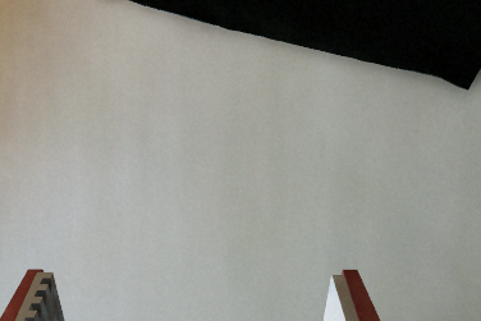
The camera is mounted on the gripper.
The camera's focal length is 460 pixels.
TCP lateral offset to the point at <316, 63> (centimetres; use signs: + is right) = +7.3
left or right from the fingertips to the point at <305, 79> = right
the point at <305, 79> camera depth (centimetres) = 30.8
camera depth of the point at <316, 63> (centimetres) = 30.3
